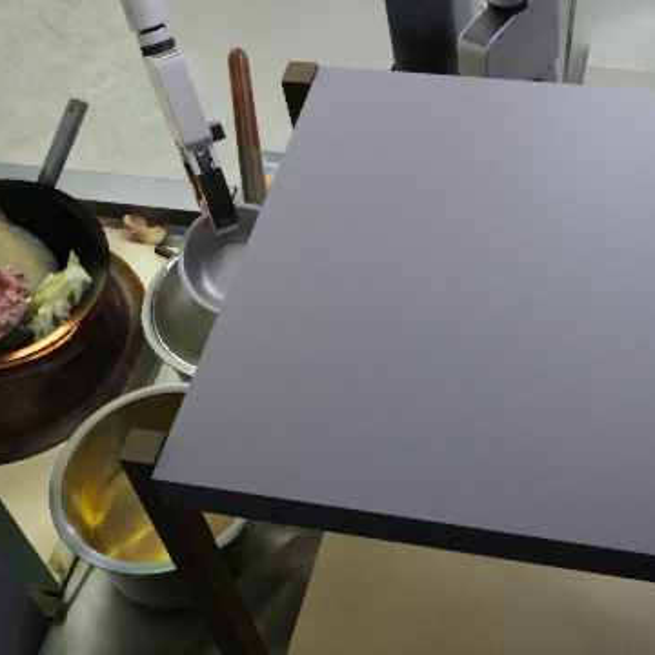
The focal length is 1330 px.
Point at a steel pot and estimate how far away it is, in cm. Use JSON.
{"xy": [170, 359], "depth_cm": 185.9}
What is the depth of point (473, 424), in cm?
101.2
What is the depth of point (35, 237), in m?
2.15
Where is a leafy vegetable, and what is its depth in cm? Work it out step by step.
Position in the image: (55, 293)
Opposite edges: (34, 332), (79, 264)
Apparent size = √((79 − 34)² + (332 − 264)²) = 82 px
Physical size ≈ 13.3 cm
Distance = focal length × physical size / apparent size = 1330 × 13.3 / 82 = 215.7 cm
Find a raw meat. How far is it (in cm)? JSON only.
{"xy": [15, 284], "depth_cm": 207.5}
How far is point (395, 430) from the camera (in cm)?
101.7
